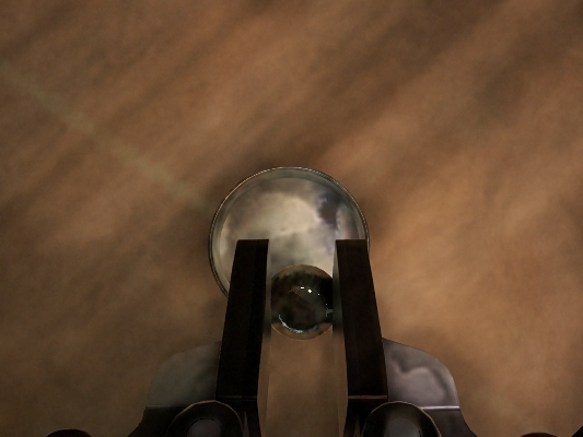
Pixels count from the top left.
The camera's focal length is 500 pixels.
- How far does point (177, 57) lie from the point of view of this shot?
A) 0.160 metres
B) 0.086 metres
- A) 0.160 metres
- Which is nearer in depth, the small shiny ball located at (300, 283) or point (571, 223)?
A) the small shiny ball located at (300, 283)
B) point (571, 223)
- A) the small shiny ball located at (300, 283)
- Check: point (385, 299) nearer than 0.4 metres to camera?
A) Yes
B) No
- A) Yes
